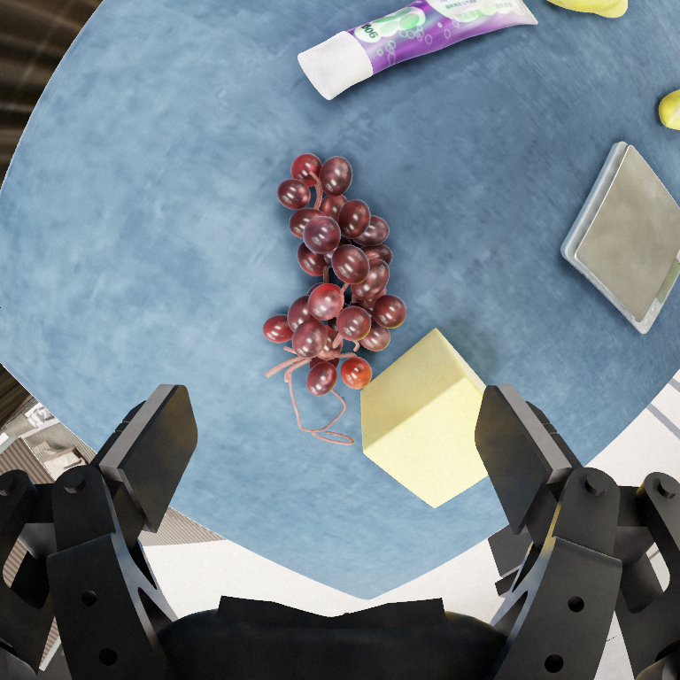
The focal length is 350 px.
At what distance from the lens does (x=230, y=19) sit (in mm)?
148

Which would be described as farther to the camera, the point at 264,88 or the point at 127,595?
the point at 264,88

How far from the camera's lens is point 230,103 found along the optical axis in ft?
0.564

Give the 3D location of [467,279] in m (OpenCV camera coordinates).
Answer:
(0.082, -0.039, 0.215)

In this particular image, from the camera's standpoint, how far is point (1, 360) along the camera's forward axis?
0.802 feet

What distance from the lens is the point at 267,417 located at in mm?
258

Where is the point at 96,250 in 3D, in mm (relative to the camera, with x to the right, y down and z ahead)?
(-176, -65, 206)

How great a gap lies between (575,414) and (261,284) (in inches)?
11.07

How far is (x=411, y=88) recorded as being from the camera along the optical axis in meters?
0.168

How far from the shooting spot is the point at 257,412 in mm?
256

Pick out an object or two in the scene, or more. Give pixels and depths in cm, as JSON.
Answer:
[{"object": "kitchen scale", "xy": [625, 235], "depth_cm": 18.1}, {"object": "dark red grapes", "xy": [360, 317], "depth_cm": 17.2}, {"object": "yellow cube", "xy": [403, 441], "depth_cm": 17.9}]

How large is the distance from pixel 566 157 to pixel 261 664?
27.3 cm

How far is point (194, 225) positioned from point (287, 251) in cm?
6.3

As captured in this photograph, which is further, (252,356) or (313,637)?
(252,356)

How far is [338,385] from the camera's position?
0.246 m

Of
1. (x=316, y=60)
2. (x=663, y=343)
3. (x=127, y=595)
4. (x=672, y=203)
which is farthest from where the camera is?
(x=663, y=343)

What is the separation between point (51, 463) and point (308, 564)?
753 mm

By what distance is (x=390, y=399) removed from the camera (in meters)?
0.202
